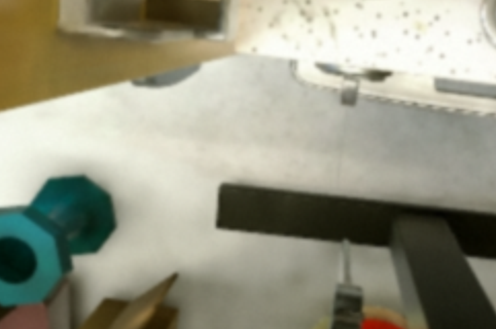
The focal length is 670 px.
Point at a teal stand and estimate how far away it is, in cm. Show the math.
Location: (54, 229)
Edges: (9, 205), (71, 270)
Apparent size = sqrt((71 - 9)^2 + (270 - 205)^2) = 90 px
True size ≈ 11.3 cm
Depth = focal length * true size / apparent size = 670 * 11.3 / 90 = 84.1 cm
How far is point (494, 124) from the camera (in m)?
1.006
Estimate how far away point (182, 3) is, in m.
0.219
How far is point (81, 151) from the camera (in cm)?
103.0
